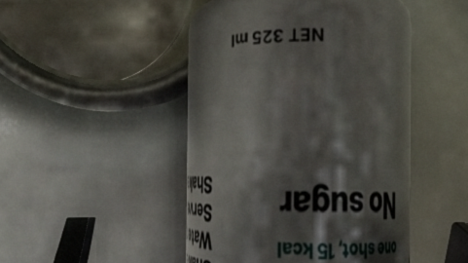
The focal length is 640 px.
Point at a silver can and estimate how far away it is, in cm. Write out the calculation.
Pixel: (312, 175)
Opposite edges: (186, 185), (410, 186)
Size in pixels = sqrt((410 - 186)^2 + (186 - 185)^2) = 224 px
True size ≈ 5.4 cm
Distance from the camera = focal length * true size / size in pixels = 640 * 5.4 / 224 = 15.4 cm
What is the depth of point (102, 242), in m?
0.19
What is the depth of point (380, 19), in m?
0.15
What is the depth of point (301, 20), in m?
0.14
